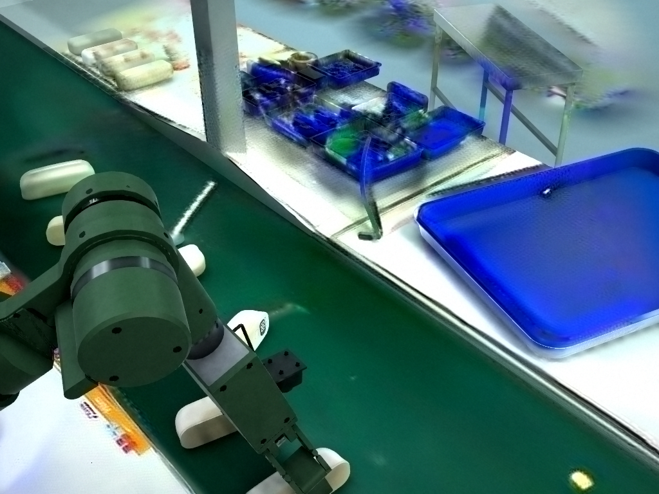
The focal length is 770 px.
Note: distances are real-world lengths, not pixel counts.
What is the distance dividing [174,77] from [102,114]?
183 millimetres

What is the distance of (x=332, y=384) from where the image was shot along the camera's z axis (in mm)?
848

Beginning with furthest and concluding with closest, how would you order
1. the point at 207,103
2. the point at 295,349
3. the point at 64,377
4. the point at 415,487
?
the point at 207,103, the point at 295,349, the point at 415,487, the point at 64,377

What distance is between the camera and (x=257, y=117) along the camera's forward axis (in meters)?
1.36

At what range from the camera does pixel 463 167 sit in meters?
1.22

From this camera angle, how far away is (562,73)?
223.8cm

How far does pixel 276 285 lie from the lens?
0.99 metres

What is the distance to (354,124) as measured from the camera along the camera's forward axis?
4.240 feet

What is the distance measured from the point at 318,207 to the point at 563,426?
1.585ft

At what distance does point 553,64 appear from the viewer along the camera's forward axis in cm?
228.4

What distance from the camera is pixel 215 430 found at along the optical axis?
0.78 meters

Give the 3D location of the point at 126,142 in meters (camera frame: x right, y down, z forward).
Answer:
(-0.343, -0.177, 1.302)

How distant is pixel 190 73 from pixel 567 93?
4.152 ft

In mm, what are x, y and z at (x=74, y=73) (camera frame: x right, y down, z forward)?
(-508, -346, 1536)

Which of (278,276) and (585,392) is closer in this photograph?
(585,392)

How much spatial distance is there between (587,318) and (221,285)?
45.3cm

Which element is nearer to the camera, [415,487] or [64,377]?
[64,377]

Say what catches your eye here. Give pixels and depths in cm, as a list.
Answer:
- blue tray (552,248): 103.5 cm
- empty blue box (455,125): 132.7 cm
